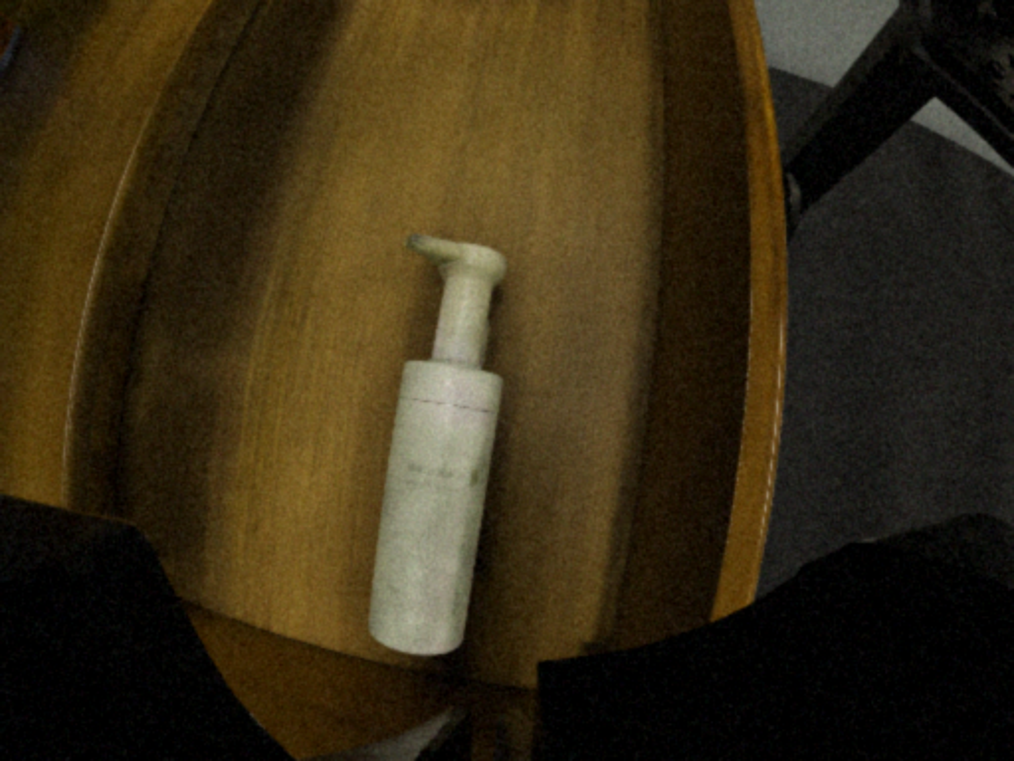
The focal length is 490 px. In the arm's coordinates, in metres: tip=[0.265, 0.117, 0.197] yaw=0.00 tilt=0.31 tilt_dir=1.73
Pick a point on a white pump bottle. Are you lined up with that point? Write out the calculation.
White pump bottle: pixel (430, 454)
Going straight down, the gripper lands at: (509, 560)
Gap right in the image ≈ -0.029 m
Gap up in the image ≈ 0.055 m
Image right, in the arm's axes = (cos(yaw), sin(yaw)) = (cos(0.00), sin(0.00)) = (1.000, 0.000)
Image up, in the arm's axes = (-sin(yaw), cos(yaw)) = (0.000, 1.000)
Move = gap right × image right + gap up × image up = -0.029 × (1.000, 0.000) + 0.055 × (0.000, 1.000) = (-0.029, 0.055) m
New position = tip + move = (0.265, 0.117) + (-0.029, 0.055) = (0.236, 0.172) m
Distance to move = √((-0.029)² + 0.055²) = 0.062 m
Lined up (within 0.02 m)? 0.062 ≥ 0.02, so no
